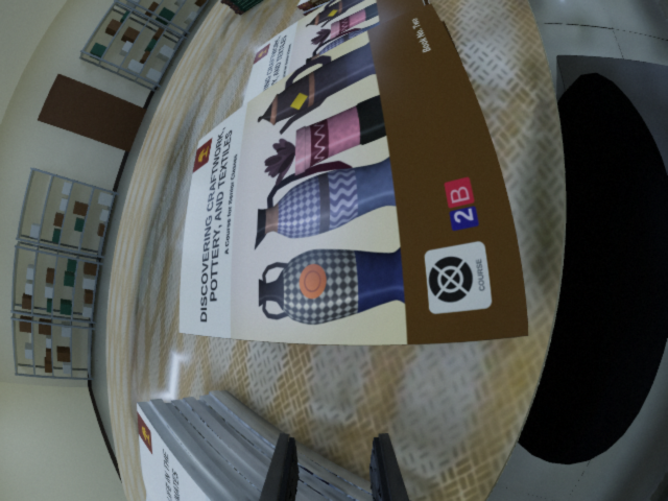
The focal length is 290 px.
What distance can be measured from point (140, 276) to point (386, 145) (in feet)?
2.180

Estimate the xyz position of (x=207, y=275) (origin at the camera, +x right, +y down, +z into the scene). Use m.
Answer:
(-0.104, 0.020, 0.226)

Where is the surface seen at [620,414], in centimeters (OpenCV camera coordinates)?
(24.6, 14.1, 13.5)

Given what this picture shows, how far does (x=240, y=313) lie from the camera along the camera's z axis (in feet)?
0.626

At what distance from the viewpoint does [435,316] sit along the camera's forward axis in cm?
11.6

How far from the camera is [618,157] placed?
19.0cm

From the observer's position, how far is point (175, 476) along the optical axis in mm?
168

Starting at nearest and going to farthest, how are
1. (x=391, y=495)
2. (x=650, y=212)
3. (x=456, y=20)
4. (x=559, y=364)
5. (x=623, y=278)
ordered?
(x=391, y=495), (x=650, y=212), (x=623, y=278), (x=456, y=20), (x=559, y=364)

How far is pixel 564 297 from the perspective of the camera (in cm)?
31.9

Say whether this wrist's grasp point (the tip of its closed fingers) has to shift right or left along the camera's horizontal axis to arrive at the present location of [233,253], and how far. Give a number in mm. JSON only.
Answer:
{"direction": "left", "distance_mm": 74}

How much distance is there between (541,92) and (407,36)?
0.404 feet

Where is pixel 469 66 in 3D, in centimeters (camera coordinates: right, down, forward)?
(12.5, -17.0, 21.3)

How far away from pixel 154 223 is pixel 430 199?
632mm

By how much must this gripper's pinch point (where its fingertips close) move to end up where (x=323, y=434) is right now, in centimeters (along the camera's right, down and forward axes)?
(-1.0, 8.6, 13.4)

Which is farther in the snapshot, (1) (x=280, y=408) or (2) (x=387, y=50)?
(1) (x=280, y=408)

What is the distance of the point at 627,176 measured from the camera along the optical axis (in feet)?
0.587

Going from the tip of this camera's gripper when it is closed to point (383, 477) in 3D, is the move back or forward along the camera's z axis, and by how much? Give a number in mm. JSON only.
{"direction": "back", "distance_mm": 23}

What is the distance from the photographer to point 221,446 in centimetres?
20.8

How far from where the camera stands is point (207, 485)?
150 millimetres

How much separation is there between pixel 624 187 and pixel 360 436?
0.351 metres

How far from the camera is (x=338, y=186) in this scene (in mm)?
160

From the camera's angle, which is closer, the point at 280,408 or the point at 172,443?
the point at 172,443

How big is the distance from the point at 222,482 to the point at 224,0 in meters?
0.939

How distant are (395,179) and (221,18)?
1.020m

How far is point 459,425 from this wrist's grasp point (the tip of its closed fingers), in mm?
122

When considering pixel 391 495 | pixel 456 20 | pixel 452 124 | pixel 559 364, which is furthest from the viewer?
pixel 559 364

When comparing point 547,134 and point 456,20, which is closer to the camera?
point 547,134
